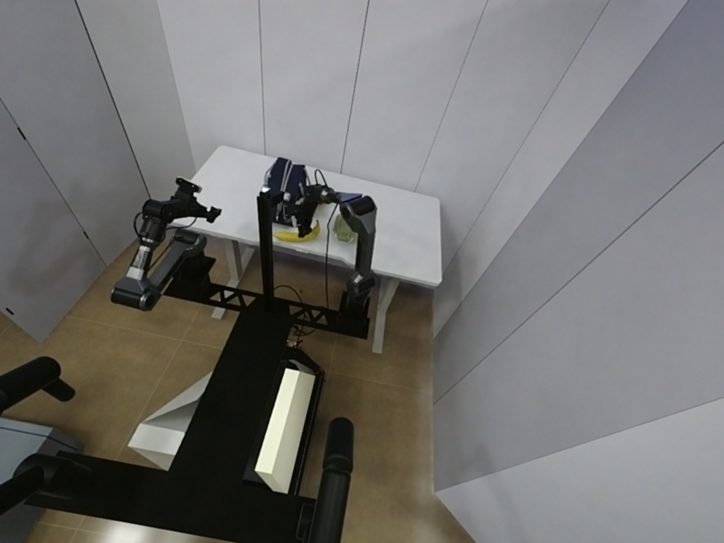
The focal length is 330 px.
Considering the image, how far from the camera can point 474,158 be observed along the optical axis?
160.0cm

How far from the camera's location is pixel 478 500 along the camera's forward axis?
130.1cm

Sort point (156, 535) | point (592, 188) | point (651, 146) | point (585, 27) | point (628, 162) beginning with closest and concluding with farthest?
1. point (651, 146)
2. point (628, 162)
3. point (592, 188)
4. point (585, 27)
5. point (156, 535)

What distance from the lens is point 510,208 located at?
4.812ft

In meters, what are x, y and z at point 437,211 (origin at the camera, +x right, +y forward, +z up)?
(0.393, 1.722, 0.312)

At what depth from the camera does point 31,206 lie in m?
1.454

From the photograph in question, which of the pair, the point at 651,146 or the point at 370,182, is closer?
the point at 651,146

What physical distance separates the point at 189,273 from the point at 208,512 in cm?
74.1

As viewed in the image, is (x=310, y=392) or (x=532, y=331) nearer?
(x=532, y=331)

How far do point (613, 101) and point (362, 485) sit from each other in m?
1.773

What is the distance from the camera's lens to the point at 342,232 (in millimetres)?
1405

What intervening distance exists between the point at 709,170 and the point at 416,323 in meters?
1.660

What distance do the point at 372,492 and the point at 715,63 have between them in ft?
6.004

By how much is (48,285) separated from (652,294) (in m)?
2.359

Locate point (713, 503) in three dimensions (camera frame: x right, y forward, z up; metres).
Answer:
(0.676, 0.636, -0.447)

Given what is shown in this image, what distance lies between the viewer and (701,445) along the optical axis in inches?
23.79

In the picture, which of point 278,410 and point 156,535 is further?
point 156,535

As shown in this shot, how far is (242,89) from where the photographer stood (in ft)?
4.990

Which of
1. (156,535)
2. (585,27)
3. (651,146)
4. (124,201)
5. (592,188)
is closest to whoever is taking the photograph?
(651,146)

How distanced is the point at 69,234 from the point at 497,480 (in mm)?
2229

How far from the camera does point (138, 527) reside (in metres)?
1.318

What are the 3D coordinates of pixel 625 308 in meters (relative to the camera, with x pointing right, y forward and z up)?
(0.611, 0.766, -0.086)

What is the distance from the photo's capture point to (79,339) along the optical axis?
172.2cm
